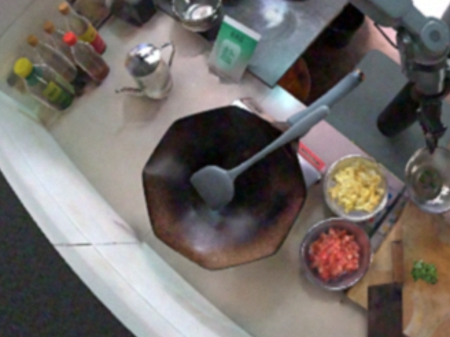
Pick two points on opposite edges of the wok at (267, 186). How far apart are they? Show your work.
Actual size ≈ 28.4 cm
Opposite edges: (246, 109), (283, 243)
Size in the image = √((283 - 246)² + (243 - 109)²) = 139 px
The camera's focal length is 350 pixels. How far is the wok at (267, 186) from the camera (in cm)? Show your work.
Distance = focal length × actual size / size in the image = 350 × 28.4 / 139 = 71.5 cm
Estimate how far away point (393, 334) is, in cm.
74.5
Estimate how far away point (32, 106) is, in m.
0.978
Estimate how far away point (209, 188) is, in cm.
73.0
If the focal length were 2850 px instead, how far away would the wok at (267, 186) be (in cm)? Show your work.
Distance = focal length × actual size / size in the image = 2850 × 28.4 / 139 = 582.3 cm
